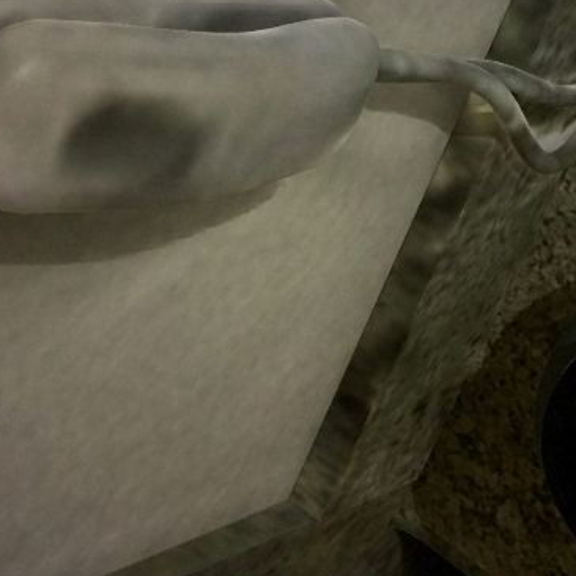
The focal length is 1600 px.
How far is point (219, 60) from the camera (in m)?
0.50
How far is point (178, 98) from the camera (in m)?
0.48
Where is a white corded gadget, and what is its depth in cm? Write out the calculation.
Position in the image: (238, 120)
Edges: (160, 28), (161, 207)
Size in the image = sqrt((161 - 160)^2 + (207 - 28)^2) = 179 px
True size ≈ 5.9 cm
Distance = focal length * true size / size in the image = 1600 * 5.9 / 179 = 52.7 cm
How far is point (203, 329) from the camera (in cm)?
71.1
